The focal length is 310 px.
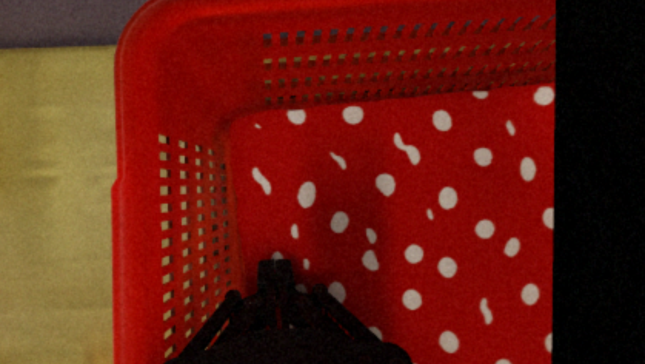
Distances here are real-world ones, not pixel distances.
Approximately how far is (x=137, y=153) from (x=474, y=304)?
0.184 meters

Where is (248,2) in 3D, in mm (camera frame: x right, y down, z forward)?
(-30, -68, 110)

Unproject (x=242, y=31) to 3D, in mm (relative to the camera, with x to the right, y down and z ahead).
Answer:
(-36, -64, 123)

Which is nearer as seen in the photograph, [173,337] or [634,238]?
[634,238]

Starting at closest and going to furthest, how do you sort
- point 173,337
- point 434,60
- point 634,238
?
point 634,238
point 173,337
point 434,60

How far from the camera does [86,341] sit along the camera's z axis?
0.188m

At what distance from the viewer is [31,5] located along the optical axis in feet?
0.485

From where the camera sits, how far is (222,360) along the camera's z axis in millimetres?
109

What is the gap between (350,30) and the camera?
0.228 meters

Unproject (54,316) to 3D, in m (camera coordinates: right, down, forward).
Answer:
(-0.187, 0.094, 0.184)

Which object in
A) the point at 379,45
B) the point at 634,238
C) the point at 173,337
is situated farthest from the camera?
the point at 379,45

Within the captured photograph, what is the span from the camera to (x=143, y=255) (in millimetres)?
104

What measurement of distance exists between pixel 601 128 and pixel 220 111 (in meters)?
0.170

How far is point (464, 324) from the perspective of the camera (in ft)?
0.608

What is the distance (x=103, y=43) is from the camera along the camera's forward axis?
0.199 m

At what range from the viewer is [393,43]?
0.492 feet

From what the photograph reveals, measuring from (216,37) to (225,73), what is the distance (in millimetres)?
24

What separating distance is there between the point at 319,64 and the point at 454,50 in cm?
6.5

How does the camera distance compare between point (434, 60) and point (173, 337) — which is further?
point (434, 60)

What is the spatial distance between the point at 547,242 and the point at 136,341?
8.08 inches

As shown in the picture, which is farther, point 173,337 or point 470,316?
point 470,316

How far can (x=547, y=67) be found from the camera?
0.196 m

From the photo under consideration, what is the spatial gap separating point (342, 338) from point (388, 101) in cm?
12.4
